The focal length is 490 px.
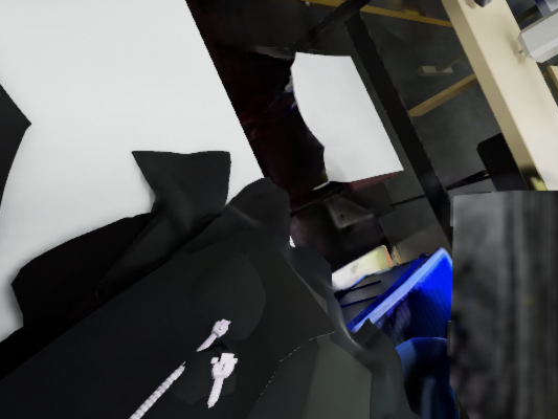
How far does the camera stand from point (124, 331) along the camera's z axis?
28.0 cm

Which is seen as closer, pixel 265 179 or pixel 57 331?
pixel 57 331

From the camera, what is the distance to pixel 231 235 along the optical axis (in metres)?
0.385

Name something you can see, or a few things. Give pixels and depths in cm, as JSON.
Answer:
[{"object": "black zipper panel", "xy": [229, 286], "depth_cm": 34.9}]

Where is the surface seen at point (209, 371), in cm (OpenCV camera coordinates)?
(-4.1, 9.5, 28.9)

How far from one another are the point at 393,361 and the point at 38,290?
301 mm

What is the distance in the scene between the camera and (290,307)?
0.370 metres

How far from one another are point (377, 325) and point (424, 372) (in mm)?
214

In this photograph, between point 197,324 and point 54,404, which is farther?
point 197,324

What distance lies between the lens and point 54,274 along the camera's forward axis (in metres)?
0.305

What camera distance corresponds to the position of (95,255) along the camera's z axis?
1.073ft

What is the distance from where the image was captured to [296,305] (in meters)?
0.375

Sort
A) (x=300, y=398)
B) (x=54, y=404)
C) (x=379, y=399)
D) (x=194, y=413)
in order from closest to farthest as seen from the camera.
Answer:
1. (x=54, y=404)
2. (x=194, y=413)
3. (x=300, y=398)
4. (x=379, y=399)

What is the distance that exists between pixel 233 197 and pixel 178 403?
0.214 m

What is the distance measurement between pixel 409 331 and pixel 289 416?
0.771 m

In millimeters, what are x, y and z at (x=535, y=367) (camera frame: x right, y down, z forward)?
(19, 12, 37)

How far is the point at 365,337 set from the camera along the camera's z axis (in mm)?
450

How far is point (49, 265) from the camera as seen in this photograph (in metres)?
0.305
